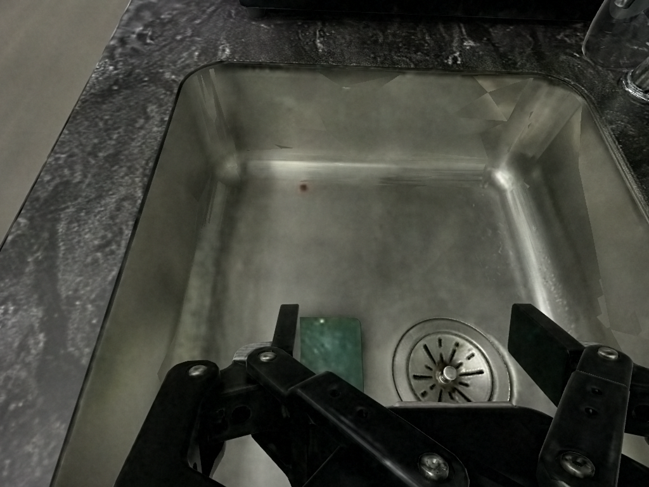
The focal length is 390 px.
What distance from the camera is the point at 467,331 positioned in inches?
15.97

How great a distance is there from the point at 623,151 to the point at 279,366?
37.5 centimetres

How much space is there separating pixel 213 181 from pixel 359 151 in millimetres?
182

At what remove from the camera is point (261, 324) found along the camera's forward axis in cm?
39.5

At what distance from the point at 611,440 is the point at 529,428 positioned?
1.6 centimetres

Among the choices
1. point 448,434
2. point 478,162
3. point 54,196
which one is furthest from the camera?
point 478,162

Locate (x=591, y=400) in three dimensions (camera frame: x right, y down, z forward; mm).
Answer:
(60, 35, 87)

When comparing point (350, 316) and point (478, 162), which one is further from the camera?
point (478, 162)

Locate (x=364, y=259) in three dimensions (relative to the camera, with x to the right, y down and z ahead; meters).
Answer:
(0.046, 0.018, 0.442)

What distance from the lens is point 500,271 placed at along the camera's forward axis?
1.431ft

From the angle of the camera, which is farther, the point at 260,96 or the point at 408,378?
the point at 260,96

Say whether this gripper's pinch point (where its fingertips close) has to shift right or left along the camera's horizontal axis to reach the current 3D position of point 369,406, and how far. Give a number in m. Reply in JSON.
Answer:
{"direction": "left", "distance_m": 0.022}

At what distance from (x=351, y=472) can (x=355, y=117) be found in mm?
409

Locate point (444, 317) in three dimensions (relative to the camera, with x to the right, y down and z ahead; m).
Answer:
(0.128, 0.079, 0.413)

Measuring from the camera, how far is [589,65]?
0.402 metres

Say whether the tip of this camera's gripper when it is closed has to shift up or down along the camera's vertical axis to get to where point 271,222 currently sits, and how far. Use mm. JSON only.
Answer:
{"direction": "up", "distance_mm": 55}

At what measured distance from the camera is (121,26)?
0.409 metres

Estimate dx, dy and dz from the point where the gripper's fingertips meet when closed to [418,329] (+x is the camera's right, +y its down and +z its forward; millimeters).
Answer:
(66, 59, 234)

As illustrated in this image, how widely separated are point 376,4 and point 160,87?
235 millimetres

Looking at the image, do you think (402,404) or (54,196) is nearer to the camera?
(402,404)

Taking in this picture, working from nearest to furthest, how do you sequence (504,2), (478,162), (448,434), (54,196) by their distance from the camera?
(448,434) → (54,196) → (504,2) → (478,162)

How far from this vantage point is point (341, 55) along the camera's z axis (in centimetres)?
39.6

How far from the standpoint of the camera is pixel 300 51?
1.305ft

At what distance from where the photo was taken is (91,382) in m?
0.227

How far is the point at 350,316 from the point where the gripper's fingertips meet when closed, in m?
0.239

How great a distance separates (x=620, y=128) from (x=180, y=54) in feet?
1.385

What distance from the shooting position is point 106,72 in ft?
1.209
